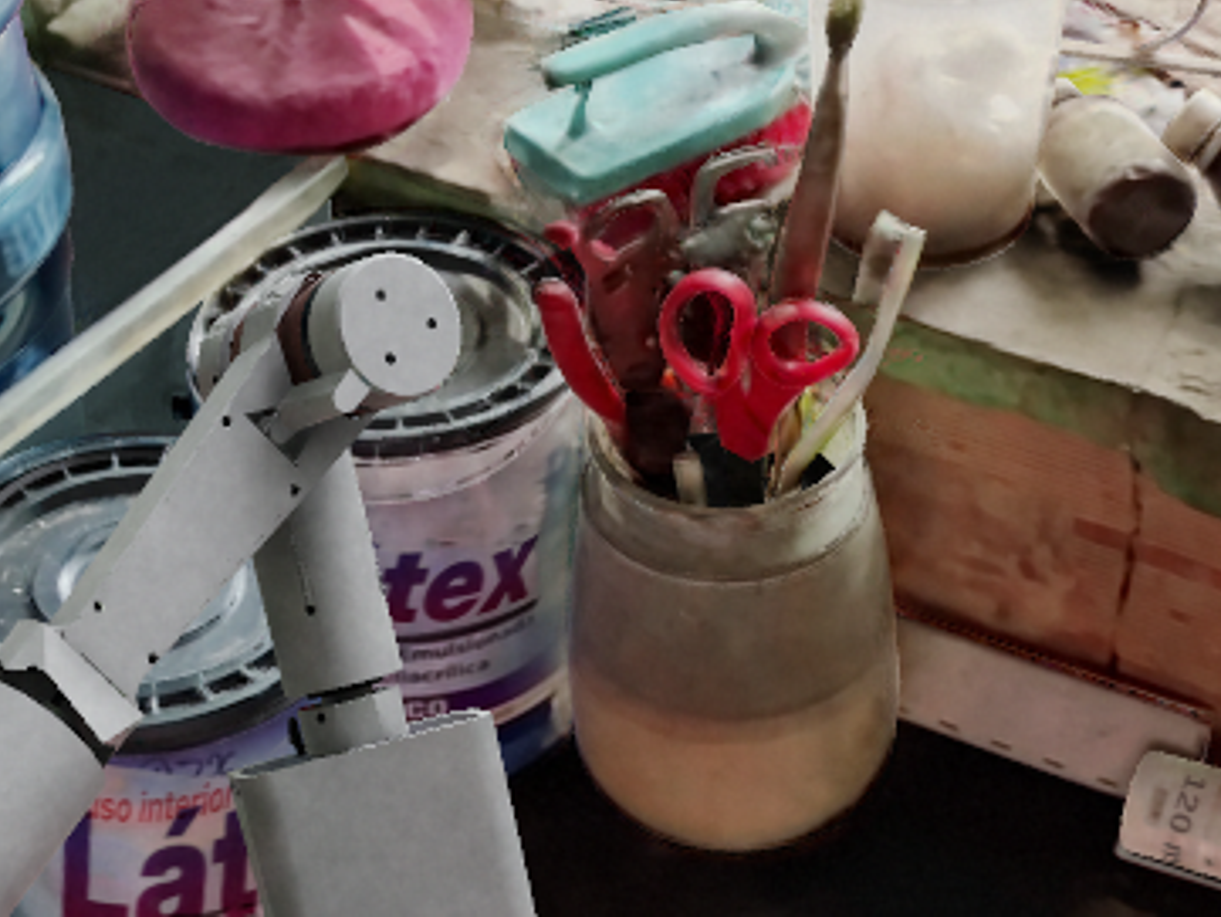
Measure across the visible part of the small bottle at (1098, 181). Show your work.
True span: about 4.5 cm
Endpoints: (1067, 209), (1153, 135)
Span in the image = sqrt((1153 - 1067)^2 + (209 - 135)^2) = 113 px
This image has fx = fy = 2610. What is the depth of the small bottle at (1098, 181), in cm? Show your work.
Depth = focal length * true span / span in the image = 2610 * 4.5 / 113 = 103.9 cm
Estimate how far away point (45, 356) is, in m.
1.107
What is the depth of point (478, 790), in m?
0.848
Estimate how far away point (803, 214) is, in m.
0.906
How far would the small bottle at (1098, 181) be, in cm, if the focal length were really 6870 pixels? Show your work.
Depth = focal length * true span / span in the image = 6870 * 4.5 / 113 = 273.6 cm
